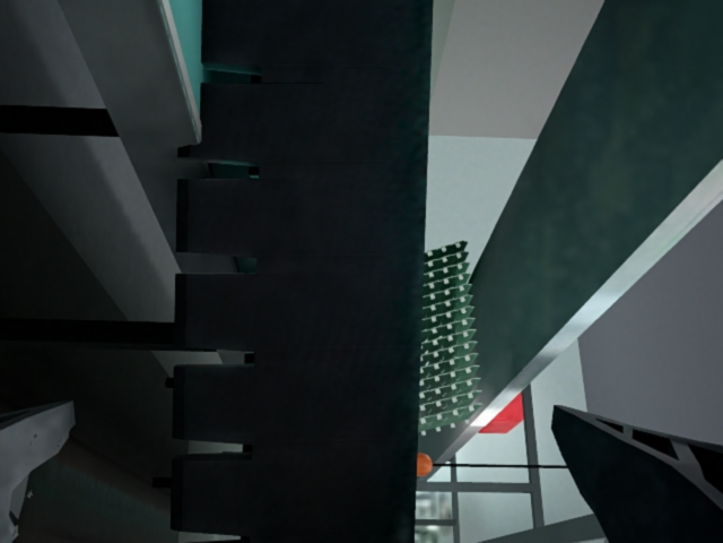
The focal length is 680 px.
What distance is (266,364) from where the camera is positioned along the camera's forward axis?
109mm

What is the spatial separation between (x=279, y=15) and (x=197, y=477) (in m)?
0.075

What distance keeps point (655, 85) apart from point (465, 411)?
1.795 ft

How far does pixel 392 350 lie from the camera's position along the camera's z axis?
0.110 metres

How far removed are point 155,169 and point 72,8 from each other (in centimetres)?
3.5

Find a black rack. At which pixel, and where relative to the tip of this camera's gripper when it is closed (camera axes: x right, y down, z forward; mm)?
(359, 384), offset (7, -6, -7)

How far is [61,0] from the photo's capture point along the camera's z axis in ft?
0.264

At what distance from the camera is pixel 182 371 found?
4.28 inches

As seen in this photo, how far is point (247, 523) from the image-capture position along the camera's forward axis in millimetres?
110

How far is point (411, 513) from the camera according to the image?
112mm

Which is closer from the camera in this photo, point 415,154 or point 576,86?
point 415,154

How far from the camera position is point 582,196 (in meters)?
1.122

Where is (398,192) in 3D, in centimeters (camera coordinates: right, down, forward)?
(0.6, -1.3, 10.9)

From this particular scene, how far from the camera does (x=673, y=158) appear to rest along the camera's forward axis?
82.3cm

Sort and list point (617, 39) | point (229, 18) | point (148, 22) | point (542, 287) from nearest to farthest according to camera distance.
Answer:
point (148, 22), point (229, 18), point (617, 39), point (542, 287)

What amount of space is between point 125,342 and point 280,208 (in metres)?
1.135

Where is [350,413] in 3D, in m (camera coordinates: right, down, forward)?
(-0.002, 0.023, 0.111)

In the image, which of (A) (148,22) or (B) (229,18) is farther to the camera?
(B) (229,18)
